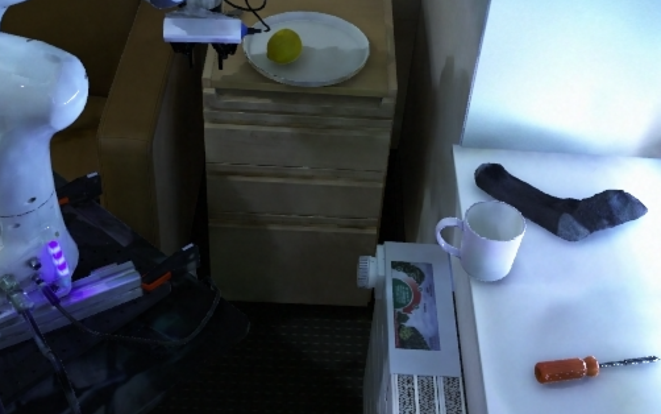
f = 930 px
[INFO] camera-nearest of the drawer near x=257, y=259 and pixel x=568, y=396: pixel x=568, y=396
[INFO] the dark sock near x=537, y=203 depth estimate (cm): 156
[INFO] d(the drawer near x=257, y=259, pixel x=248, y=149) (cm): 33
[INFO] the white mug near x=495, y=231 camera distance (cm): 146
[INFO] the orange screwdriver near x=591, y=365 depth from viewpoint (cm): 130
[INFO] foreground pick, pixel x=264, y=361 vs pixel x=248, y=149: pixel x=248, y=149
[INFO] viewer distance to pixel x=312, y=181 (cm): 202
